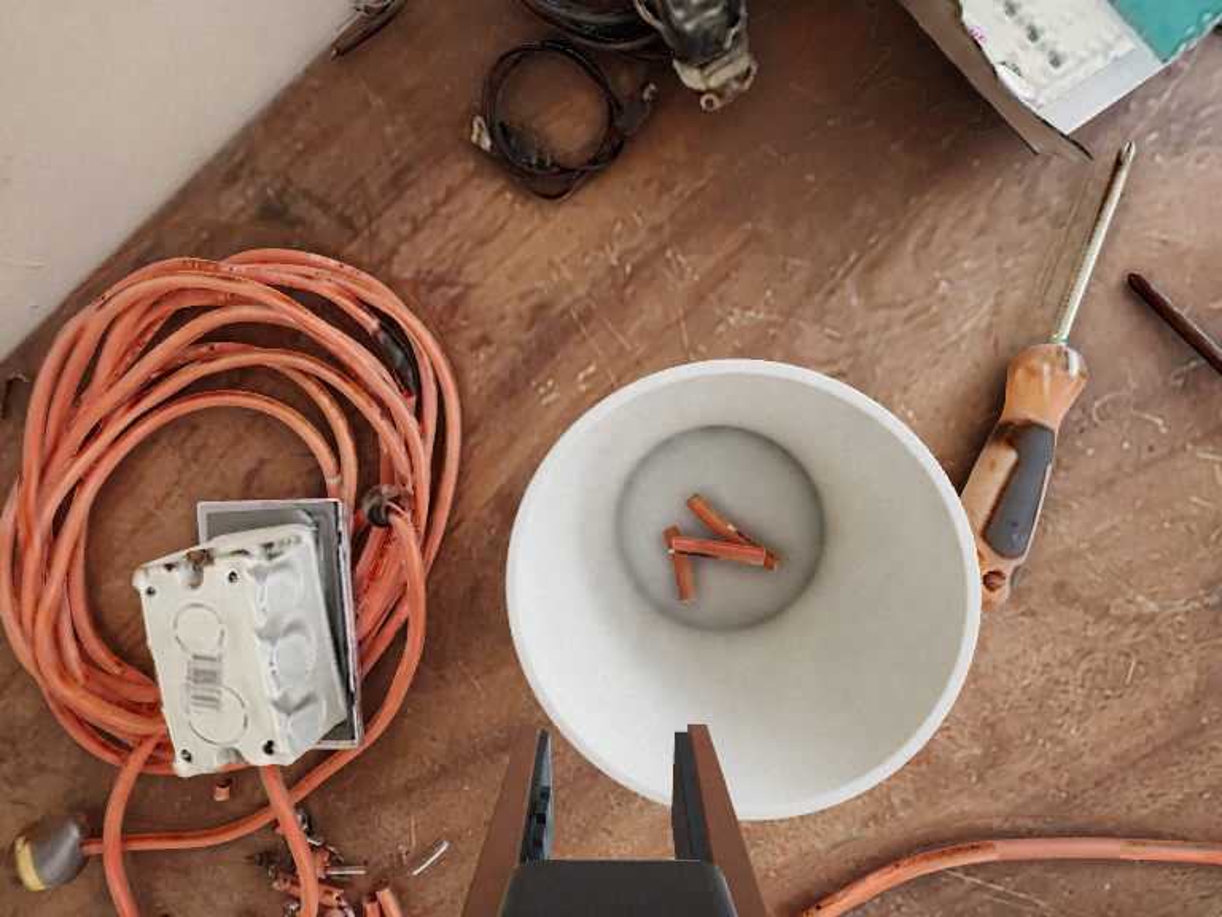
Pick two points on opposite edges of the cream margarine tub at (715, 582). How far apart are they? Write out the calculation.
True span ≈ 13.6 cm
Edges: (509, 545), (978, 630)
Span in pixels = sqrt((978 - 509)^2 + (630 - 545)^2) = 477 px
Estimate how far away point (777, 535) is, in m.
0.284
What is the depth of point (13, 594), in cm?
33.0
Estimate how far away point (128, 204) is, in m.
0.315
